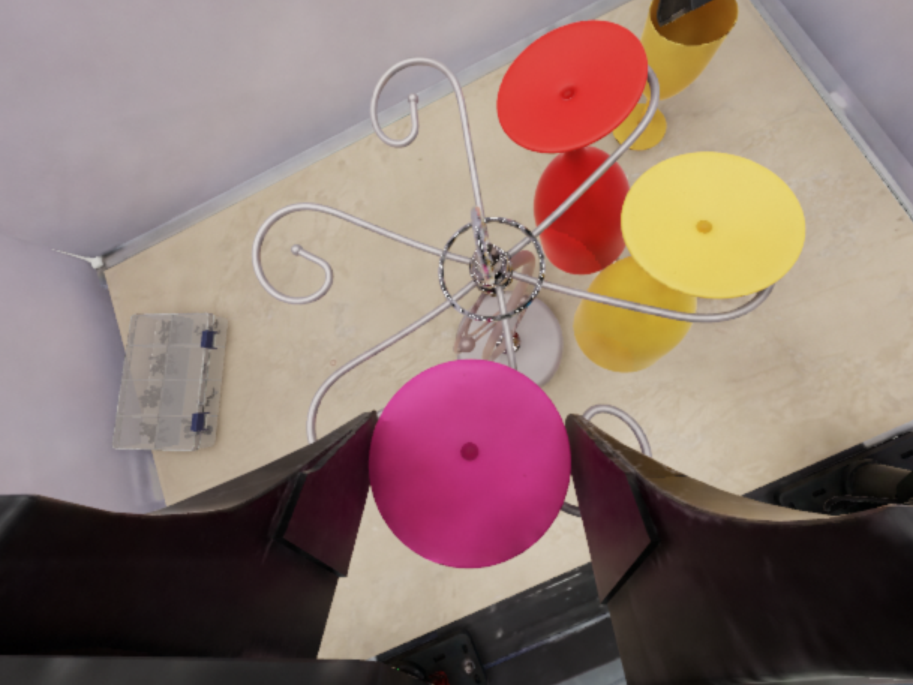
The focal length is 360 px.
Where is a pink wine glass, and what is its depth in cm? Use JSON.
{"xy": [471, 445], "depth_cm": 14.2}
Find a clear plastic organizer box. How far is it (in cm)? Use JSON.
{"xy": [180, 348], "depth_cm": 52.6}
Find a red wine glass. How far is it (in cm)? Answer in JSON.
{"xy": [606, 59], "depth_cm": 18.2}
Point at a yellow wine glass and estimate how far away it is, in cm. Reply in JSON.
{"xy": [682, 207], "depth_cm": 17.1}
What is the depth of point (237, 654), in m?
0.068
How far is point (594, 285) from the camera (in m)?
0.268
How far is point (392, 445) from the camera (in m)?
0.137
